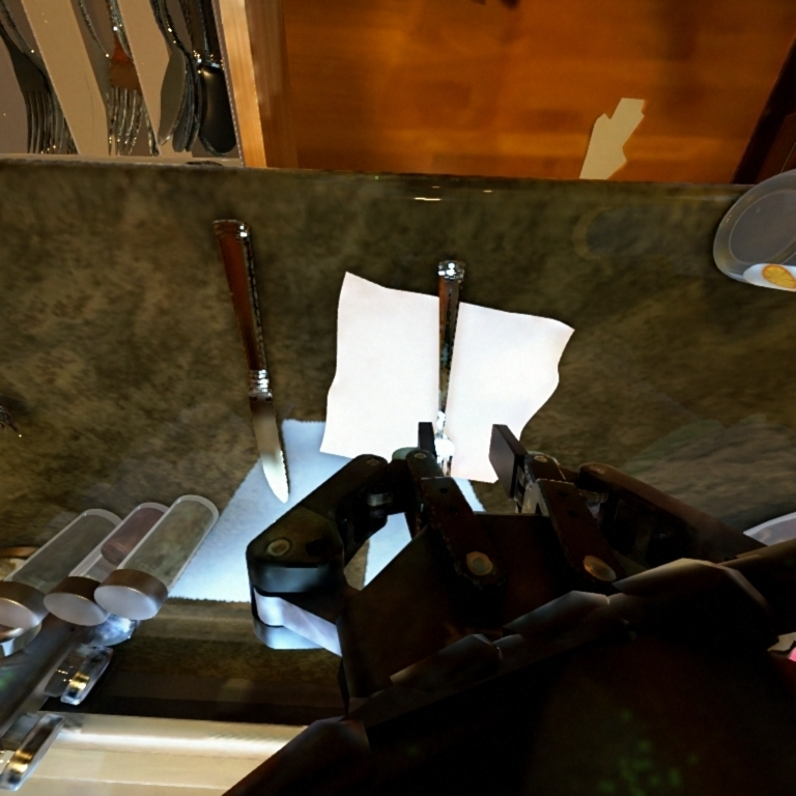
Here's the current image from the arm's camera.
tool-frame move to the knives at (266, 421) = Left: 14.2 cm; down: 2.2 cm; forward: 7.7 cm.
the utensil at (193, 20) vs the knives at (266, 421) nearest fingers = The knives.
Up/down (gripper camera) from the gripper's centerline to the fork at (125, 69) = Up.
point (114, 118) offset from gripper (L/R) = Left: 28.0 cm.
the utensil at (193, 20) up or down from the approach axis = Up.
